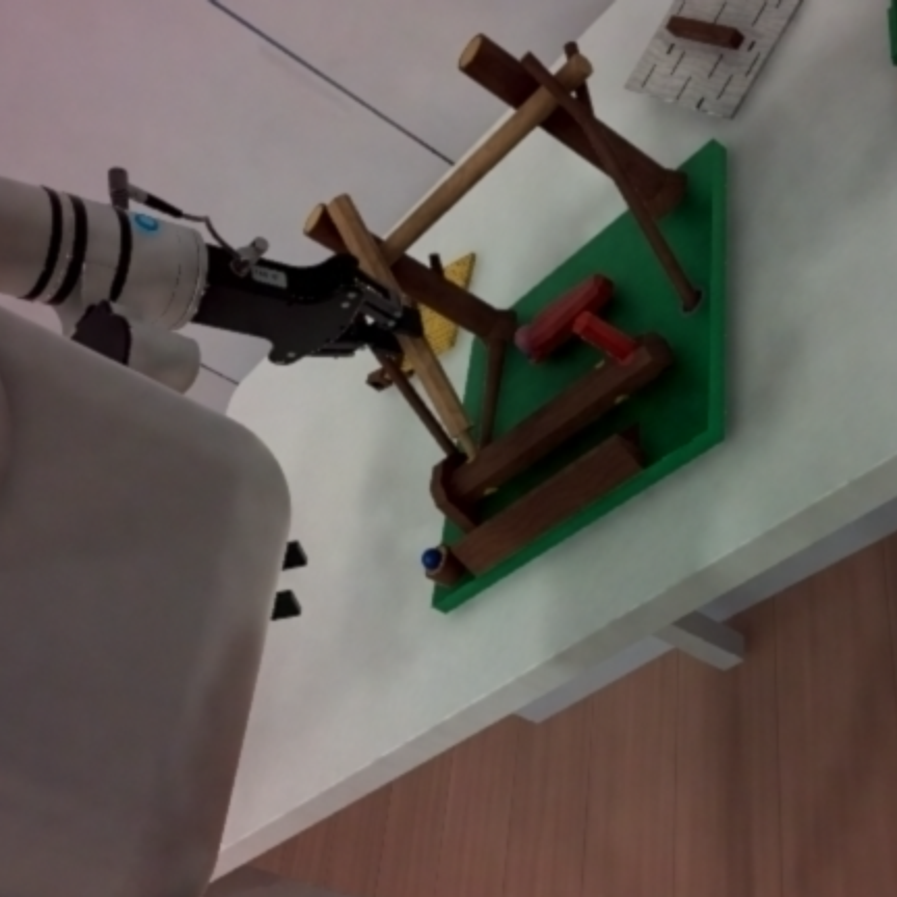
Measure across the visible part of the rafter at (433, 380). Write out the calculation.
Real span: about 8.4 cm
Edges: (410, 336), (474, 454)
Apparent span = sqrt((474 - 410)^2 + (454 - 336)^2) = 134 px
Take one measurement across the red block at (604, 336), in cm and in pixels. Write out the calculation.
Real span: about 3.5 cm
Edges: (577, 319), (631, 353)
Apparent span = sqrt((631 - 577)^2 + (353 - 319)^2) = 64 px
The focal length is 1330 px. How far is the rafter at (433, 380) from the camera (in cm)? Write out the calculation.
Depth = focal length * real span / apparent span = 1330 * 8.4 / 134 = 83.4 cm
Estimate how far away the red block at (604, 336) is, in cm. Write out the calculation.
Depth = focal length * real span / apparent span = 1330 * 3.5 / 64 = 72.7 cm
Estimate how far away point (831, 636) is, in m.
1.66
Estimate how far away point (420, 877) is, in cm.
216.7
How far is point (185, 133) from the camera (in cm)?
119.1
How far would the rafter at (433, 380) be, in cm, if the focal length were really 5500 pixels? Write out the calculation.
Depth = focal length * real span / apparent span = 5500 * 8.4 / 134 = 344.8 cm
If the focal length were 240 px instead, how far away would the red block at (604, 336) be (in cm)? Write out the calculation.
Depth = focal length * real span / apparent span = 240 * 3.5 / 64 = 13.1 cm
